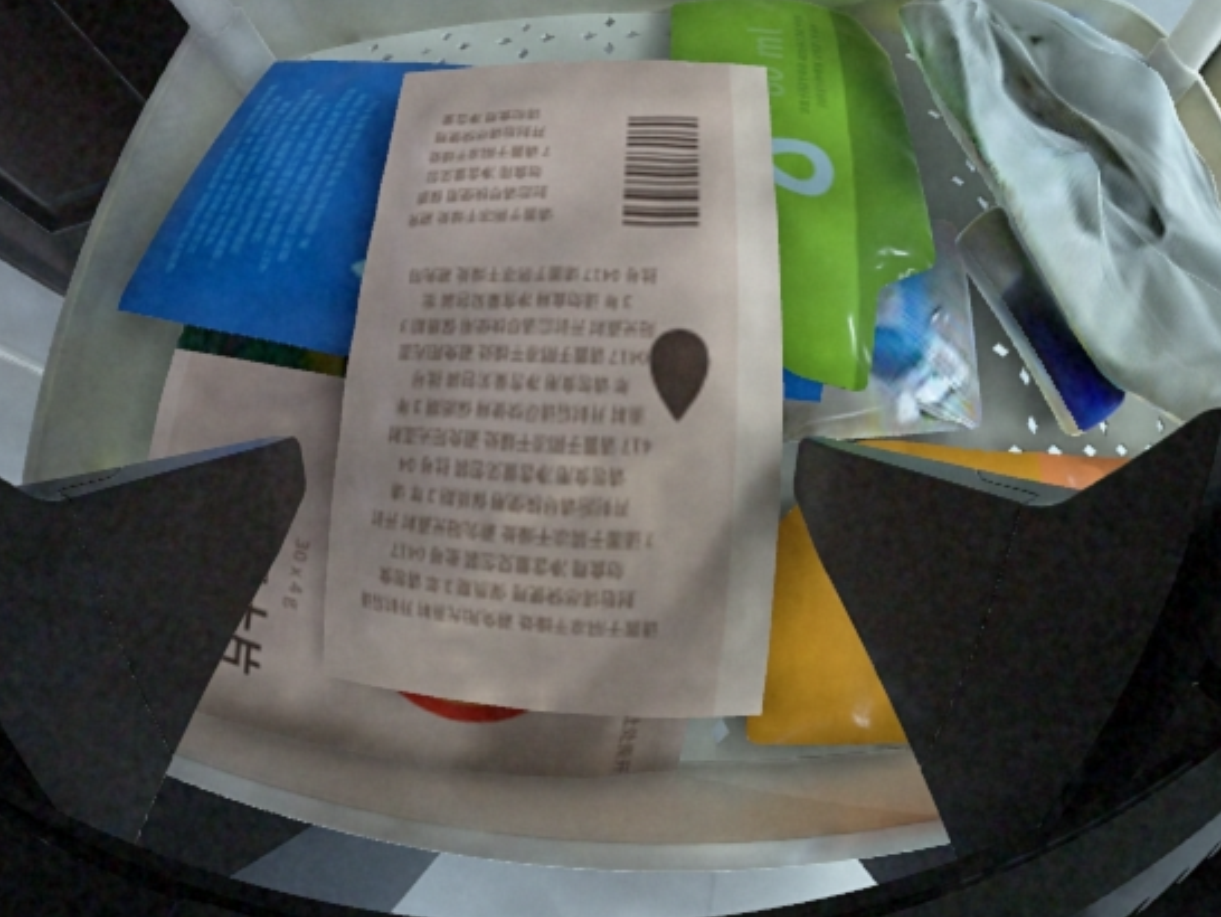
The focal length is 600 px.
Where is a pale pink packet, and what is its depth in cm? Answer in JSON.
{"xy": [589, 412], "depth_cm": 10.1}
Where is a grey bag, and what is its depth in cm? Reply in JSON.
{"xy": [1139, 173], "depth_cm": 9.6}
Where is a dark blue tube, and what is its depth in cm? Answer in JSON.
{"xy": [1056, 358], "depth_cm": 10.6}
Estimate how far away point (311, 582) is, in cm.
11.0
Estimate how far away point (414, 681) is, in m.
0.101
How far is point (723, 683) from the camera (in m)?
0.095
